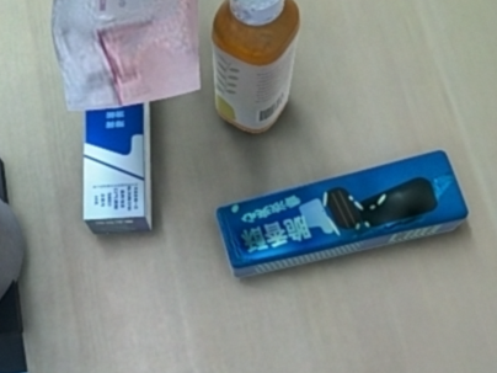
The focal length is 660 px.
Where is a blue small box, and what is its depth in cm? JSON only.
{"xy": [428, 201], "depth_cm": 54.4}
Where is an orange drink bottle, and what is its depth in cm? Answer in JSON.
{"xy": [251, 88], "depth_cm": 53.5}
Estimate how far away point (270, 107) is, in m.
0.57
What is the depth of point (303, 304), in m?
0.57
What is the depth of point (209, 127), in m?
0.63
